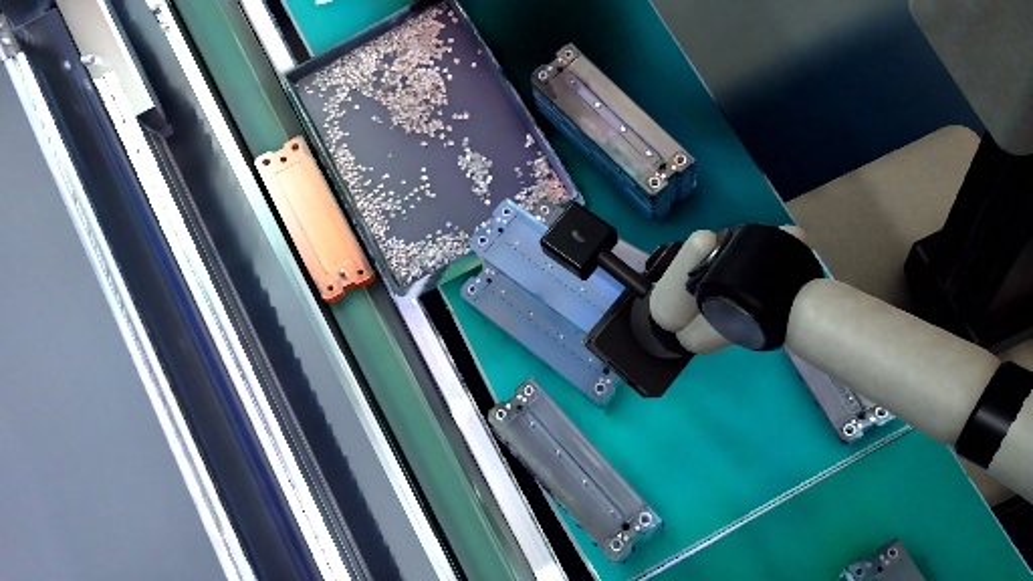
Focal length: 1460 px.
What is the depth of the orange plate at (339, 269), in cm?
137.9
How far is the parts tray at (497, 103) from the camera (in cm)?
138.8
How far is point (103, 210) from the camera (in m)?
1.442
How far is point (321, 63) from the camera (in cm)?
143.5
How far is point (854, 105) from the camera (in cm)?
219.2
